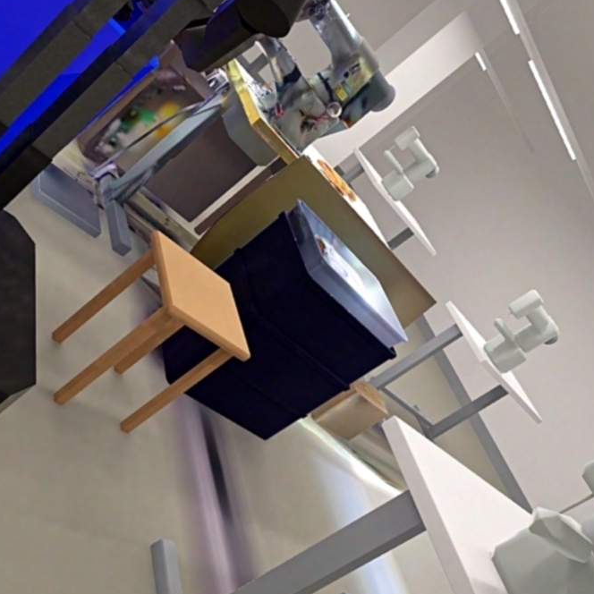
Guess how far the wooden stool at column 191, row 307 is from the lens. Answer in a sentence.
From the lens, the wooden stool at column 191, row 307 is about 1.70m away.
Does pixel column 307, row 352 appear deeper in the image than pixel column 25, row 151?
Yes
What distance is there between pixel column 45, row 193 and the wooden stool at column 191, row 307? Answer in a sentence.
In the real scene, pixel column 45, row 193 and the wooden stool at column 191, row 307 are separated by 1.01m, point to point.
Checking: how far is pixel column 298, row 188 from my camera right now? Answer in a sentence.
Pixel column 298, row 188 appears at a camera distance of 2.54m.
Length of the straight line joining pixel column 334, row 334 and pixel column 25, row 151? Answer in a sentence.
Taking depth into account, pixel column 334, row 334 and pixel column 25, row 151 are 1.34m apart.
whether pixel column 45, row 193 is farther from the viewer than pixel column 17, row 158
Yes
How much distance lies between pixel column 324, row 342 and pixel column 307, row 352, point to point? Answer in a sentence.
Pixel column 324, row 342 and pixel column 307, row 352 are 0.07m apart.
